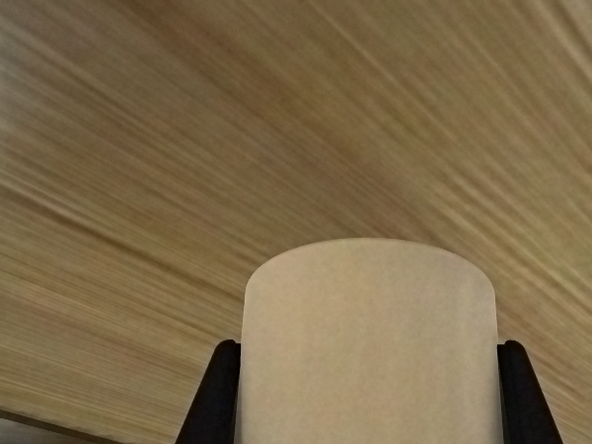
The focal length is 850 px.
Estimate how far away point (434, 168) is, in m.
0.16
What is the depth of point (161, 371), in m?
0.26
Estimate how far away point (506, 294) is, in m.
0.21
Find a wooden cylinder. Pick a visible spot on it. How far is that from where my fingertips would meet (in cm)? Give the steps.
Where the fingertips would meet: at (379, 373), depth ≈ 9.8 cm
Wooden cylinder: at (353, 338), depth ≈ 8.2 cm
Ahead = object depth − fingertip depth = 8.2 − 9.8 = -1.6 cm
Right of the fingertips ≈ -0.2 cm
Down from the fingertips ≈ -0.6 cm
Total distance = √(ahead² + right² + down²) = √((-1.6)² + (-0.2)² + (-0.6)²) = 1.7 cm
